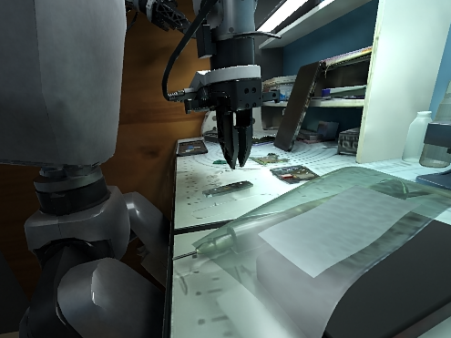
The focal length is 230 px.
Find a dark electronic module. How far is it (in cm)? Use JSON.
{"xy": [233, 189], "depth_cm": 29.1}
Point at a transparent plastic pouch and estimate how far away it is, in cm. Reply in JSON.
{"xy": [281, 255], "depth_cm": 12.3}
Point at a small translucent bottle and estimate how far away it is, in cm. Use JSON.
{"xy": [419, 130], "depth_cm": 29.9}
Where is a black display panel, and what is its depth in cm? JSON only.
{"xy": [296, 98], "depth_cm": 44.2}
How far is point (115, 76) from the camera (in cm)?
28.6
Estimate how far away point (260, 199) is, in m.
0.27
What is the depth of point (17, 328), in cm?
101.5
